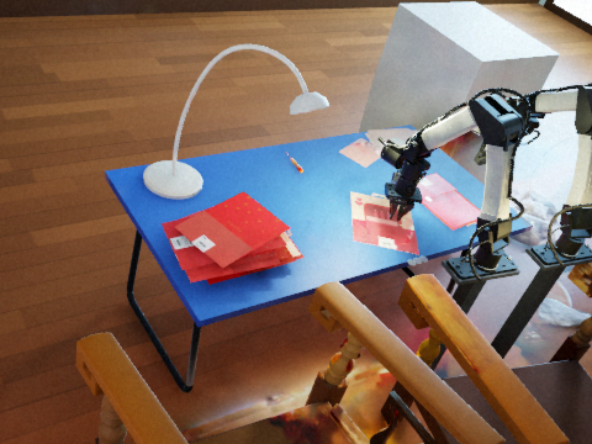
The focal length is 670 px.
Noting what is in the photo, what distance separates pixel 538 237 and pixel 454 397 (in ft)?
5.451

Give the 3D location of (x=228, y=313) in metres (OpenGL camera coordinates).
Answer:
(-0.159, -0.218, -1.570)

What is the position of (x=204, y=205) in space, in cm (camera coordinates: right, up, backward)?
(-25.7, 4.6, -185.9)

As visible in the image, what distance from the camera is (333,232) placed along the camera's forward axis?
1904 mm

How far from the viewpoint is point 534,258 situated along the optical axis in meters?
1.894

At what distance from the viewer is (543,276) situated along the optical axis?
198.1 centimetres

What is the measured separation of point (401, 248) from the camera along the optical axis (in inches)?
75.51

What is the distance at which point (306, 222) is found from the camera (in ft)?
6.264

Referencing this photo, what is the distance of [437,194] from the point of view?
2.163 m

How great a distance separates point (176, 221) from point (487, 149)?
0.793 metres

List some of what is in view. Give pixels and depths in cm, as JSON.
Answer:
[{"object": "desk lamp", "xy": [181, 183], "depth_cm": 187.9}, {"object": "red gift bag", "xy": [217, 233], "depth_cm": 166.9}]

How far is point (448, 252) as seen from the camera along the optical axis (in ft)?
6.496

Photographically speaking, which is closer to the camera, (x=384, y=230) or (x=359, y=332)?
(x=359, y=332)

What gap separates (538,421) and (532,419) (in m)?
0.013

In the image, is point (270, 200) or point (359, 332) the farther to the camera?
point (270, 200)

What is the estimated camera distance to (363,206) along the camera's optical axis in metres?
2.033

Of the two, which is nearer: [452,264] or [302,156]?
[452,264]

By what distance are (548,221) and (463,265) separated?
148.6 centimetres
